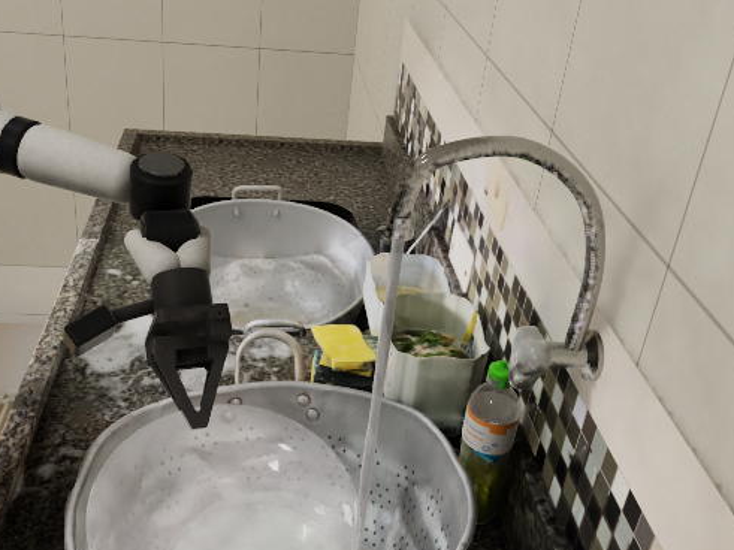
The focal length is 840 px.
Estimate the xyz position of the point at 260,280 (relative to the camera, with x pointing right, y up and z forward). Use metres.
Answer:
(-0.225, -0.011, 1.774)

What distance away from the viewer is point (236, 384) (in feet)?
3.796

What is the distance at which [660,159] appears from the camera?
75.0 centimetres

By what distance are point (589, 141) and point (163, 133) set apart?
4.358 feet

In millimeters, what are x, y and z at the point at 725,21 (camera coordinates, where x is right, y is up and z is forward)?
(276, 195, 654)

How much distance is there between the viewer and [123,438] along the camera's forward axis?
40.79 inches

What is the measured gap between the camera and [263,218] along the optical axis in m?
1.710

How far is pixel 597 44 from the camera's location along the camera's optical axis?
891 millimetres

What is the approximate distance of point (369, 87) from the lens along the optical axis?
253.0cm

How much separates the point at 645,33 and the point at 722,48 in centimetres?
13.8

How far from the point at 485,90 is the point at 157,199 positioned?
64.1cm

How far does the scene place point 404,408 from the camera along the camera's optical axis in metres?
1.106

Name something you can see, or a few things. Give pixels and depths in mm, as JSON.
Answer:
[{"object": "yellow sponge", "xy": [346, 353], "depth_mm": 1220}, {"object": "clear dish soap bottle", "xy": [485, 407], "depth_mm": 955}]

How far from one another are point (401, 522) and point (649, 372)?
1.490 feet

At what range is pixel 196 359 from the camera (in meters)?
0.768

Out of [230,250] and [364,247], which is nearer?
[364,247]

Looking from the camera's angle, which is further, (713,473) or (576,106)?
(576,106)

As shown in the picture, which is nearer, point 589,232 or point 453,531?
point 589,232
